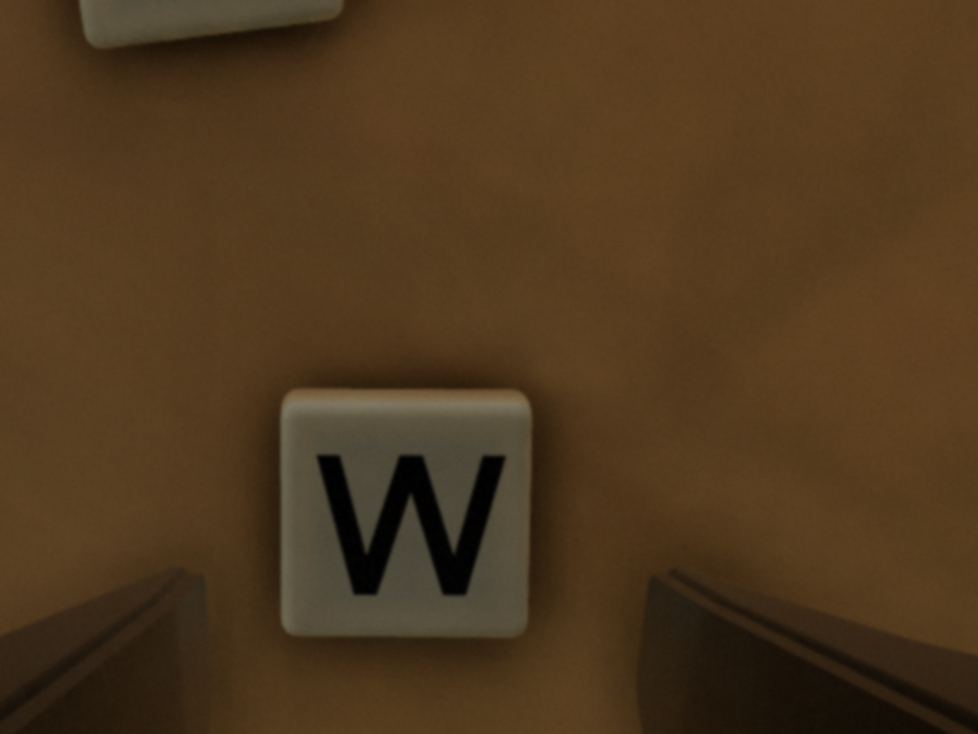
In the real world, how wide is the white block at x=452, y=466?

0.019 metres

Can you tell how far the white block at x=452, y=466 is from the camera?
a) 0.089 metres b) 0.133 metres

b

